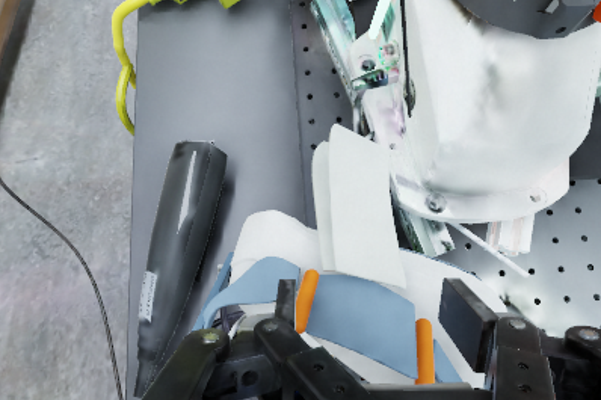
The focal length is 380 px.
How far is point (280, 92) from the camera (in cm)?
37.0
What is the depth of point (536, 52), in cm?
21.8
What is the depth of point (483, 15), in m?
0.212
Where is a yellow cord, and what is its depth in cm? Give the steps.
Position in the image: (130, 129)
Edge pixels: (125, 66), (125, 126)
Apparent span = 126 - 66 = 60 px
Actual span ≈ 6.5 cm
Depth = focal length * actual span / apparent span = 380 * 6.5 / 60 = 41.2 cm
